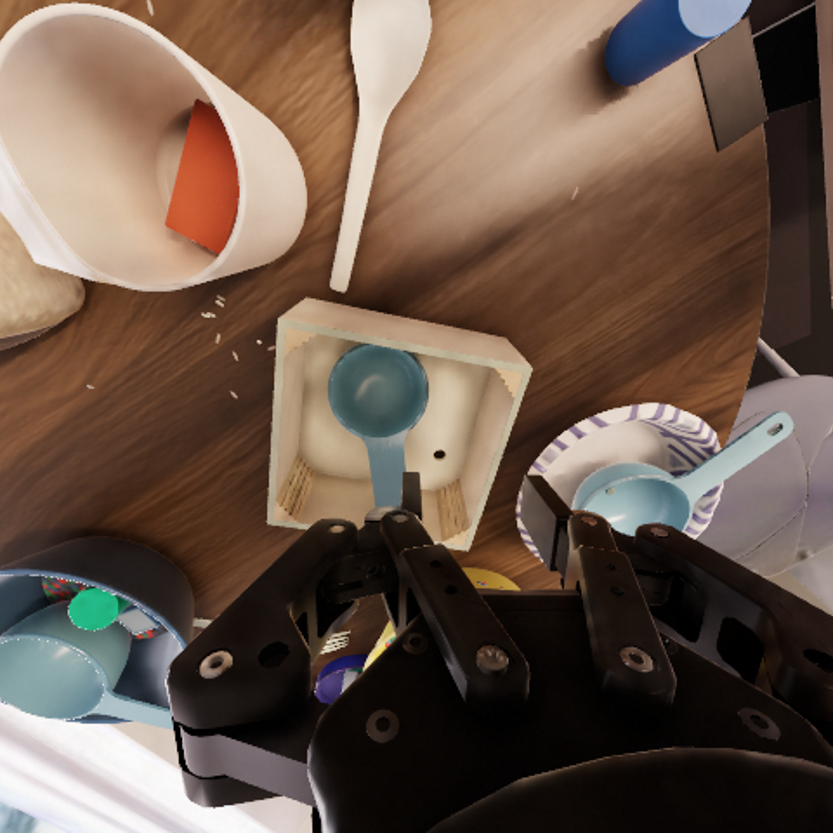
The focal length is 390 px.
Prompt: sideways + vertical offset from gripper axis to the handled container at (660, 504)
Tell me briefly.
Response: Shift 6.7 inches to the right and 2.7 inches down.

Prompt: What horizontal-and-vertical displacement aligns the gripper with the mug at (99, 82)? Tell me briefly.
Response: Roughly 5.5 inches to the left and 6.2 inches up.

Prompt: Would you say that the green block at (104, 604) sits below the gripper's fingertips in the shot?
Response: Yes.

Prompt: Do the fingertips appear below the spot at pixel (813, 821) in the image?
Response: No.

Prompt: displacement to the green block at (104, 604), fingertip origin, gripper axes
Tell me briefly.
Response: 9.0 inches to the left, 4.5 inches down and 2.8 inches forward.

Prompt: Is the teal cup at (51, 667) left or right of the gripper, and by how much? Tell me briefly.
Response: About 12.9 inches to the left, I think.

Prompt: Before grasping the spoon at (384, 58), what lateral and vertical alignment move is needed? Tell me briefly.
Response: Just 1.5 inches to the left and 7.8 inches up.

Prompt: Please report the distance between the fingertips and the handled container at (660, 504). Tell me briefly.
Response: It's 8.6 inches.

